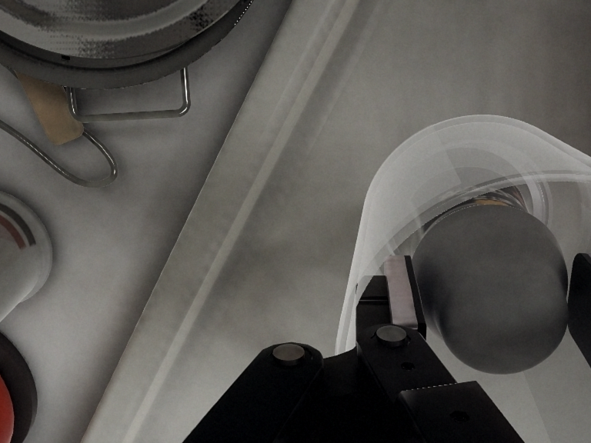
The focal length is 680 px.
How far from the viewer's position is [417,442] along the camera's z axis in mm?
92

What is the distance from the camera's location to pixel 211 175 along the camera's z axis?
0.637 ft

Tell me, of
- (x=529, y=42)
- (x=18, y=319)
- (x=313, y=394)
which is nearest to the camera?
(x=313, y=394)

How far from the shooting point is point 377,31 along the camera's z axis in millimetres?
201

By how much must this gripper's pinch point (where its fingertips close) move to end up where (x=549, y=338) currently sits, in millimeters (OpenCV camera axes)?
(8, 9, -18)

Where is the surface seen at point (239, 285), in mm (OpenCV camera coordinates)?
(-19, 22, 233)

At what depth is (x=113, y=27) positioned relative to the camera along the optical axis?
172 millimetres

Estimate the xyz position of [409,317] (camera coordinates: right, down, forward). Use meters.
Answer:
(0.022, 0.019, 0.132)

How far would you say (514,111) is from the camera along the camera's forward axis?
0.206 metres

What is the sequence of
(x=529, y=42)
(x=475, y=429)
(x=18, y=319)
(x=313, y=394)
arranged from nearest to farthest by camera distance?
(x=475, y=429) → (x=313, y=394) → (x=529, y=42) → (x=18, y=319)

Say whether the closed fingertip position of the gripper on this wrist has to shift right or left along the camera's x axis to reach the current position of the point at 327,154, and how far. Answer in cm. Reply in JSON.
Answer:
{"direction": "left", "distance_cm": 3.7}

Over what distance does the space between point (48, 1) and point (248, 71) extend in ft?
0.208

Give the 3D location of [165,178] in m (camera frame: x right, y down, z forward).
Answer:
(-0.043, -0.014, 0.227)

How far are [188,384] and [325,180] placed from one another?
92mm

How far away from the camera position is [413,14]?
0.650ft

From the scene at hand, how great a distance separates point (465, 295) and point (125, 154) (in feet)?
0.416

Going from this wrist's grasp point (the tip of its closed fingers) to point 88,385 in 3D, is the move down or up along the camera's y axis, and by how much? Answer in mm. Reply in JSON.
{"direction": "down", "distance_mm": 45}

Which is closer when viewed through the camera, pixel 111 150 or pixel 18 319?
pixel 111 150

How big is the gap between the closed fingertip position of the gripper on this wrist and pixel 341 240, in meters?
0.067

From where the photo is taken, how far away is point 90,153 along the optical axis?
0.226 m

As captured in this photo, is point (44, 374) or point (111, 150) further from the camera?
point (44, 374)

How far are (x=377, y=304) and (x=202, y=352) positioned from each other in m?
0.113

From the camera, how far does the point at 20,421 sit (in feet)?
0.836

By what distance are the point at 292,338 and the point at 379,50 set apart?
0.102m

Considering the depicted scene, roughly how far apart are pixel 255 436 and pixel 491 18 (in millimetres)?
147

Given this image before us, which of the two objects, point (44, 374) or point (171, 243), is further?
point (44, 374)

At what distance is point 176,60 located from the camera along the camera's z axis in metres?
0.175
